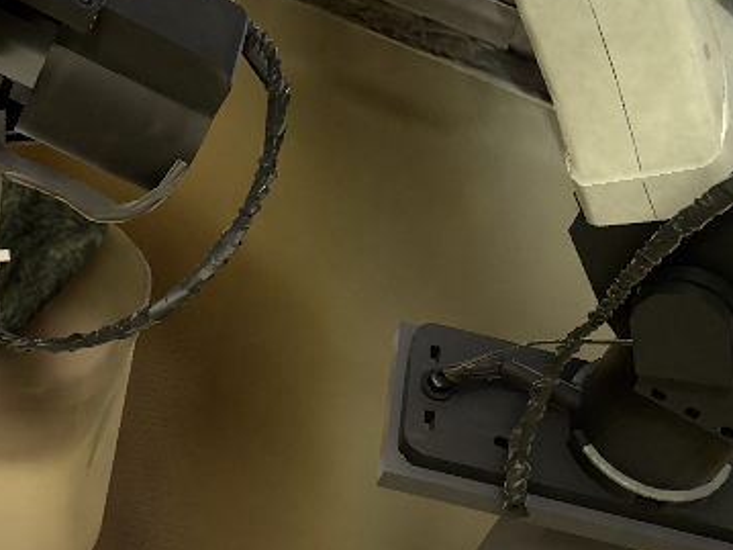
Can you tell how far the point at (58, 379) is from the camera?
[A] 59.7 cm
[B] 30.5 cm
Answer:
[A]
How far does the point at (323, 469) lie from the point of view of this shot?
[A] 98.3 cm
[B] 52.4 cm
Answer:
[A]
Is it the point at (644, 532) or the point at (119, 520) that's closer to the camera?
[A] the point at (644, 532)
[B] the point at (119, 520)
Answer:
[A]
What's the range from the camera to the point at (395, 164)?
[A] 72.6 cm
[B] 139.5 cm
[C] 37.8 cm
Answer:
[A]
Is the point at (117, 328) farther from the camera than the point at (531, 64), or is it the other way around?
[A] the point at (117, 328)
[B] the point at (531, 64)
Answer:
[B]
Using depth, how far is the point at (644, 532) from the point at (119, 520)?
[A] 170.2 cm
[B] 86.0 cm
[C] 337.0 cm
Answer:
[B]
